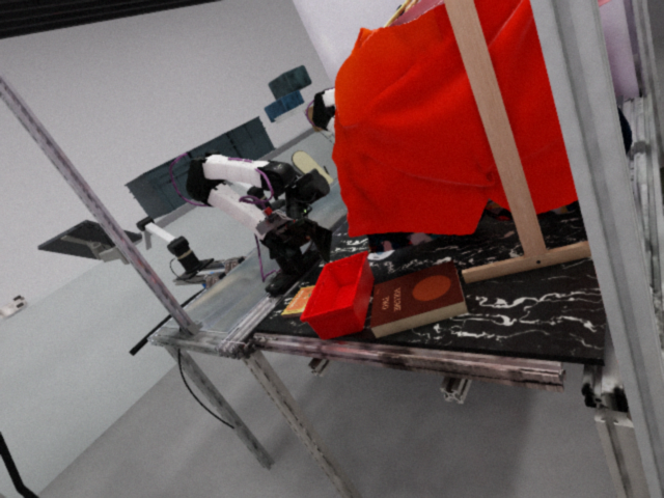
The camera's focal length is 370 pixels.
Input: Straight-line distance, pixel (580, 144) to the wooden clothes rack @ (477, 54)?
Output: The distance is about 0.314 m.
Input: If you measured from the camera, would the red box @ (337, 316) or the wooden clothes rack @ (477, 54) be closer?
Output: The wooden clothes rack, I think.
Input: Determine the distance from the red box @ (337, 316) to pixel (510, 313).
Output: Close to 0.297 m.
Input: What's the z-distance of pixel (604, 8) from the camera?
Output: Close to 1.101 m.
